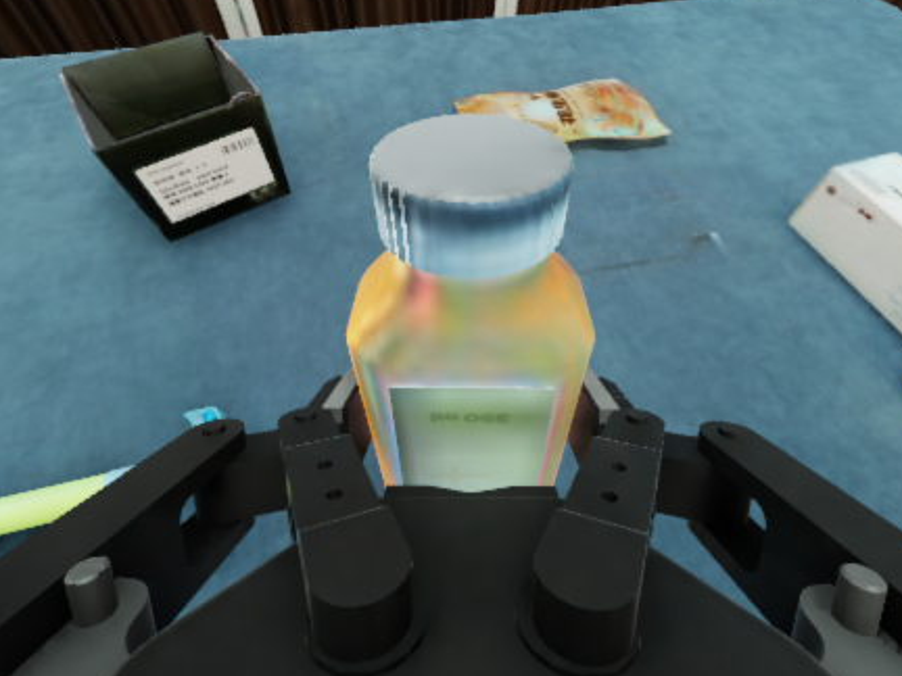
1. Aligning with the black open box at pixel [220, 126]. Lateral correction? Vertical correction? Round it. Don't use digits.
Left sixteen centimetres; up eleven centimetres.
2. Find: distance between gripper tips and the white box at pixel [863, 209]. Round it. Don't use digits.
Thirty-four centimetres.
3. tcp to the black open box at pixel [220, 126] along the approach axis, how far
Round it. Don't use digits.
Eighteen centimetres.
